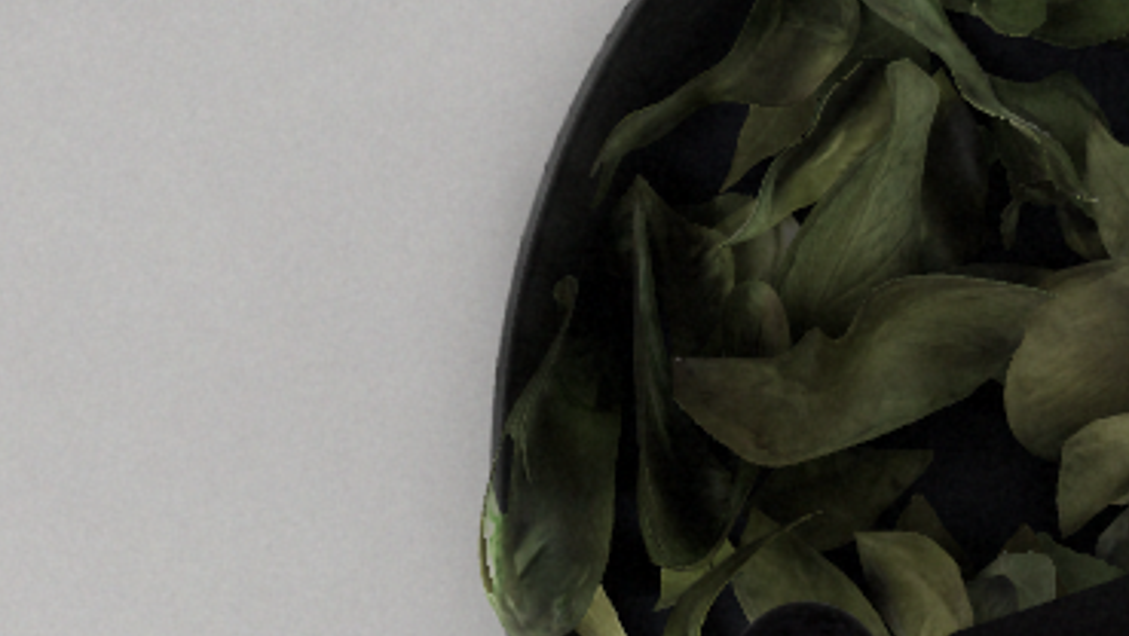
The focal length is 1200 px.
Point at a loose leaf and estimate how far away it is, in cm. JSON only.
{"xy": [904, 325], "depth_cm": 16.6}
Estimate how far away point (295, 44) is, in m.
0.172
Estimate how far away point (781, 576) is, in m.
0.170
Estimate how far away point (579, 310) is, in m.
0.162
